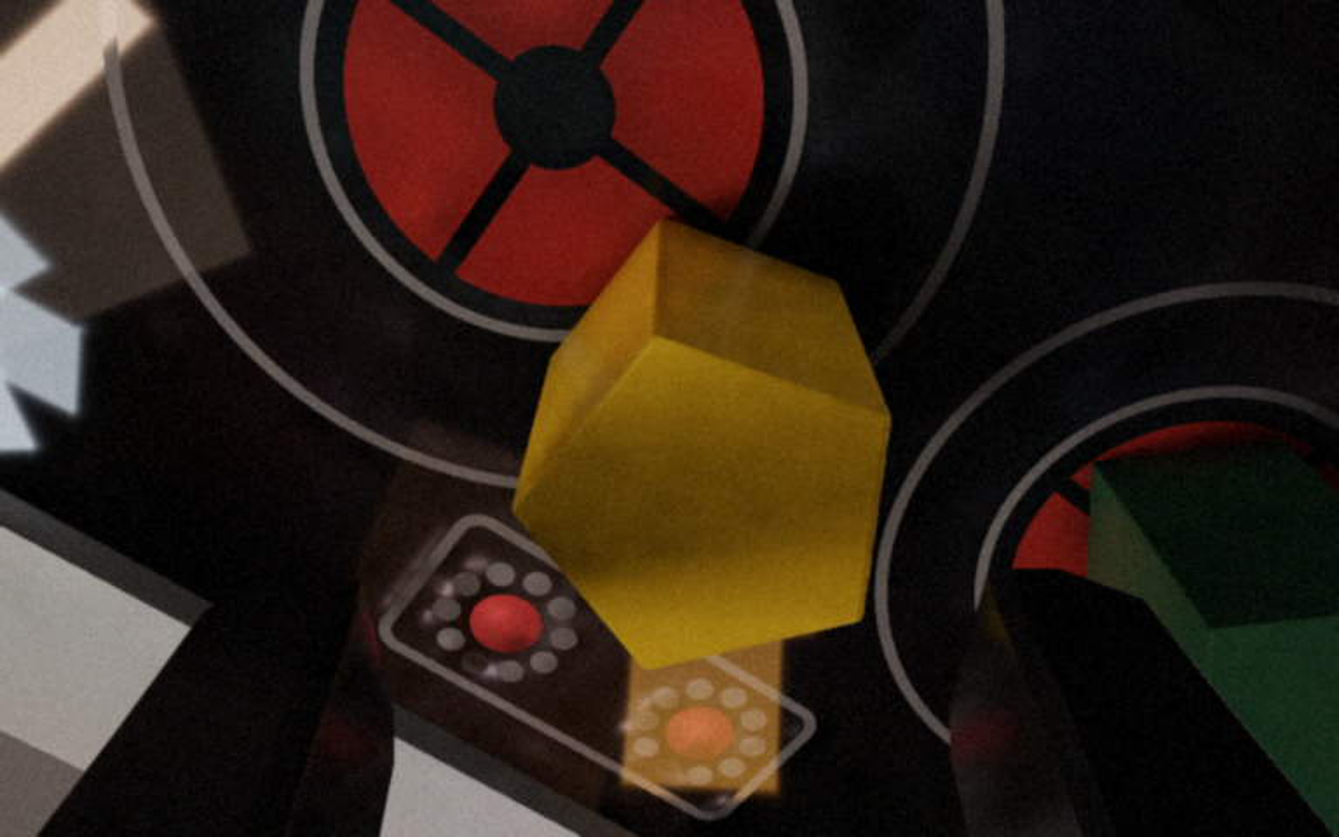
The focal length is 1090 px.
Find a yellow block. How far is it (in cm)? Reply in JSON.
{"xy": [719, 482], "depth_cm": 10.9}
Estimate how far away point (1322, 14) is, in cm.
12.6
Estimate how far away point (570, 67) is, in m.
0.129
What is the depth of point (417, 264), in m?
0.140
